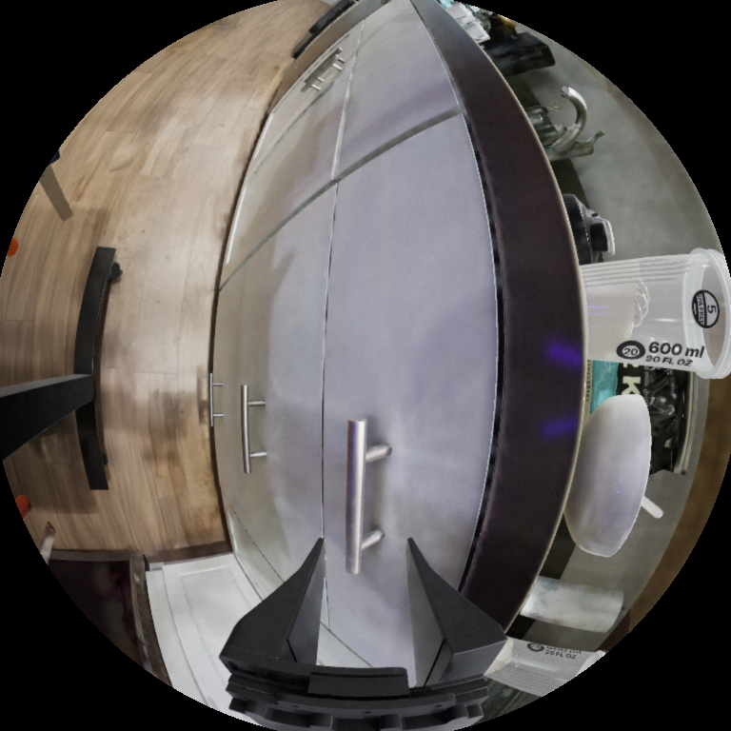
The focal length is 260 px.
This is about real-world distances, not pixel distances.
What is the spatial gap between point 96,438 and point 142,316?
0.402 m

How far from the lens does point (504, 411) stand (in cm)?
11.3

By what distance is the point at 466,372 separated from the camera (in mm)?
137

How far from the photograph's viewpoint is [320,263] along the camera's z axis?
0.251 meters

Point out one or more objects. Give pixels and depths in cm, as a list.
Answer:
- white bowl [622, 457]: 11.5 cm
- drawer [229, 322]: 52.8 cm
- white paper towel roll [543, 594]: 36.0 cm

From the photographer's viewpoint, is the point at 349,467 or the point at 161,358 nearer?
the point at 349,467

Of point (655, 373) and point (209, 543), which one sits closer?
point (655, 373)

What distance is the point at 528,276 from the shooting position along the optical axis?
10.4cm

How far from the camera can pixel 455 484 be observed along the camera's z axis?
138mm

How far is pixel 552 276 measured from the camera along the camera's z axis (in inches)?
3.73

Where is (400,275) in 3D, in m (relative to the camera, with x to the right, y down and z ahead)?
(0.025, -0.063, 0.174)

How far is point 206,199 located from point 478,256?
3.377 ft

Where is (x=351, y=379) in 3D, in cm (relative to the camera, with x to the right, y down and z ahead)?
(-1.1, 1.1, 20.9)

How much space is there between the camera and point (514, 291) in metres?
0.110

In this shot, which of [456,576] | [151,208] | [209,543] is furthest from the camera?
[209,543]

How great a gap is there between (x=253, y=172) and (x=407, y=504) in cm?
88.3

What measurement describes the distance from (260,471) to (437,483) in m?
0.321

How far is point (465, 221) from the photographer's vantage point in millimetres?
135
